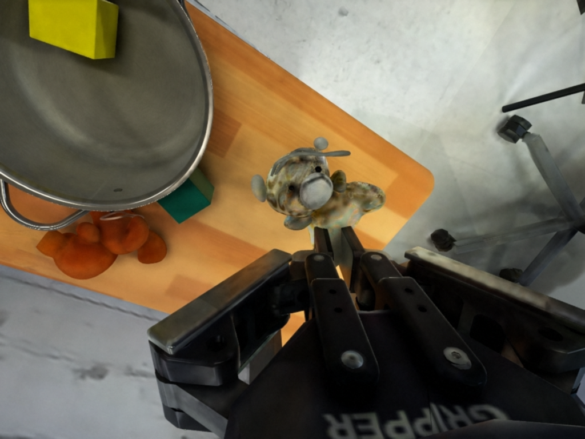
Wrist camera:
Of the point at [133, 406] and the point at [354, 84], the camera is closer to the point at [133, 406].
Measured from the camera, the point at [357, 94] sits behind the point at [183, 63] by 57.8 cm.
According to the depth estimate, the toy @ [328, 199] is 14.4 cm from the camera.
